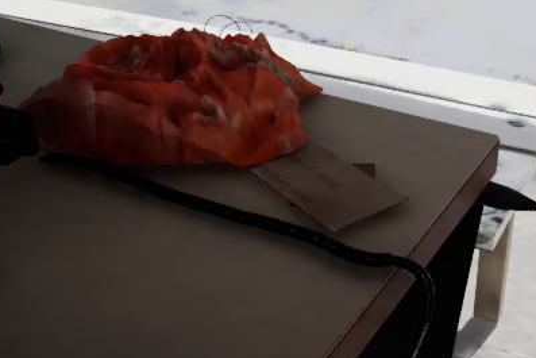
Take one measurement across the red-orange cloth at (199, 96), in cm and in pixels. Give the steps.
Real size ≈ 12.2 cm
Edges: (33, 92), (301, 99)
Size in pixels = sqrt((301 - 33)^2 + (99 - 92)^2) = 268 px
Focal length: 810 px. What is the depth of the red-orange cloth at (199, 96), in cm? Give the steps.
Distance from the camera = focal length * real size / size in pixels = 810 * 12.2 / 268 = 36.9 cm
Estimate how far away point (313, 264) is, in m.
0.305
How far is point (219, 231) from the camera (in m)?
0.321
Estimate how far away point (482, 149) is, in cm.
37.1
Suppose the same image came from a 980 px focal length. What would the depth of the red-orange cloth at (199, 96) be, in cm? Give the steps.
Distance from the camera = focal length * real size / size in pixels = 980 * 12.2 / 268 = 44.6 cm
